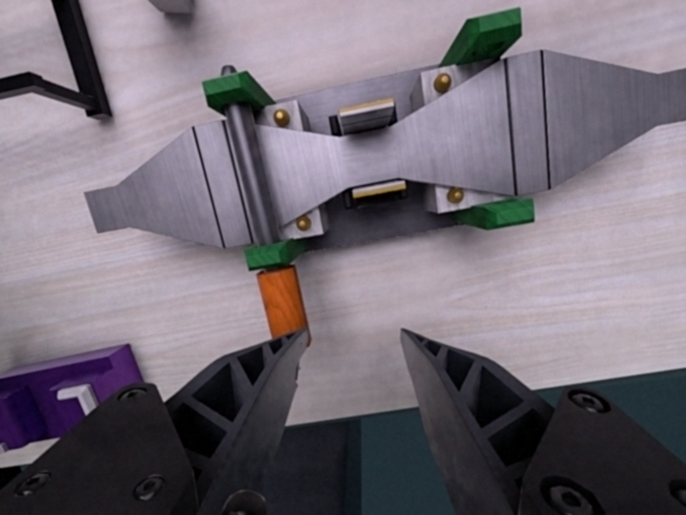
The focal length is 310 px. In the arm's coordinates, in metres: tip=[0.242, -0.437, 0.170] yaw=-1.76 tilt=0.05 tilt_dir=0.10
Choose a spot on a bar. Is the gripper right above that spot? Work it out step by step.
Bar: at (258, 217)
Where the gripper would land: (356, 279)
Error right in the picture ≈ -0.041 m
Error up in the picture ≈ 0.043 m
Picture right, in the arm's axes = (cos(yaw), sin(yaw)) = (cos(-1.76), sin(-1.76)) = (-0.188, -0.982)
Picture up, in the arm's axes = (-sin(yaw), cos(yaw)) = (0.982, -0.188)
Move = error right × picture right + error up × picture up = -0.041 × (-0.188, -0.982) + 0.043 × (0.982, -0.188) = (0.050, 0.032) m
Goal = tip + move = (0.242, -0.437) + (0.050, 0.032) = (0.292, -0.405) m
Length of the move = √(0.050² + 0.032²) = 0.059 m
Lined up (within 0.02 m)? 0.059 ≥ 0.02, so no
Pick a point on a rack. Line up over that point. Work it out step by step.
Rack: at (94, 102)
Where the gripper would land: (356, 279)
Error right in the picture ≈ -0.146 m
Error up in the picture ≈ 0.105 m
Picture right, in the arm's axes = (cos(yaw), sin(yaw)) = (cos(-1.76), sin(-1.76)) = (-0.188, -0.982)
Picture up, in the arm's axes = (-sin(yaw), cos(yaw)) = (0.982, -0.188)
Move = error right × picture right + error up × picture up = -0.146 × (-0.188, -0.982) + 0.105 × (0.982, -0.188) = (0.131, 0.124) m
Goal = tip + move = (0.242, -0.437) + (0.131, 0.124) = (0.373, -0.313) m
Length of the move = √(0.131² + 0.124²) = 0.180 m
Lined up to begin with (within 0.02 m)? 0.180 ≥ 0.02, so no
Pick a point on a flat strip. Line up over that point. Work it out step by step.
Flat strip: at (564, 104)
Where the gripper would land: (356, 279)
Error right in the picture ≈ 0.086 m
Error up in the picture ≈ 0.088 m
Picture right, in the arm's axes = (cos(yaw), sin(yaw)) = (cos(-1.76), sin(-1.76)) = (-0.188, -0.982)
Picture up, in the arm's axes = (-sin(yaw), cos(yaw)) = (0.982, -0.188)
Move = error right × picture right + error up × picture up = 0.086 × (-0.188, -0.982) + 0.088 × (0.982, -0.188) = (0.070, -0.101) m
Goal = tip + move = (0.242, -0.437) + (0.070, -0.101) = (0.312, -0.538) m
Length of the move = √(0.070² + (-0.101)²) = 0.123 m
Lined up to begin with (within 0.02 m)? 0.123 ≥ 0.02, so no
